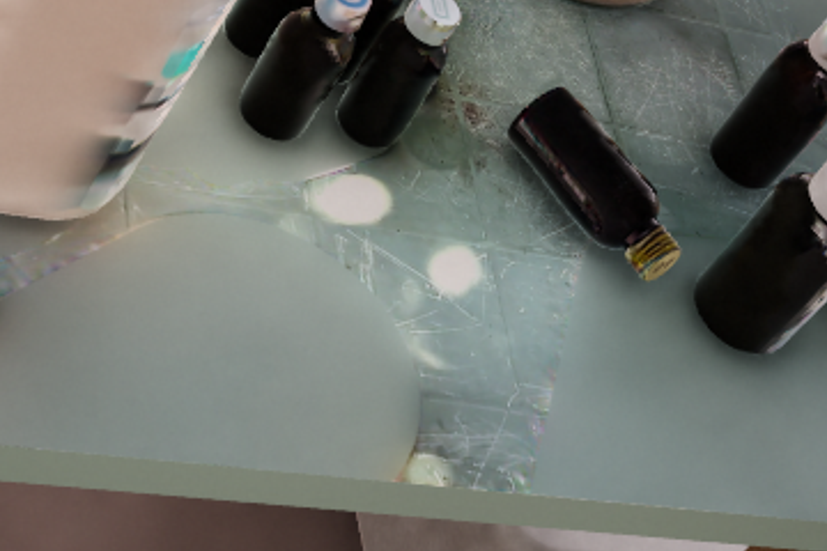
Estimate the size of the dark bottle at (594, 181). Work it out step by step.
Actual size ≈ 9.9 cm
Edge pixels: (528, 104), (640, 234)
Size in pixels = √((640 - 528)² + (234 - 104)²) = 172 px
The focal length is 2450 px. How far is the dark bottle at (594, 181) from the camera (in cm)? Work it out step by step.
Distance = focal length · actual size / size in pixels = 2450 · 9.9 / 172 = 141.0 cm
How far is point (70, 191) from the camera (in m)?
1.221
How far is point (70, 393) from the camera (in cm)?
118.5
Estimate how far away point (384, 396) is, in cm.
127.1
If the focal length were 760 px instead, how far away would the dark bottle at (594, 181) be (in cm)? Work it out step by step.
Distance = focal length · actual size / size in pixels = 760 · 9.9 / 172 = 43.7 cm
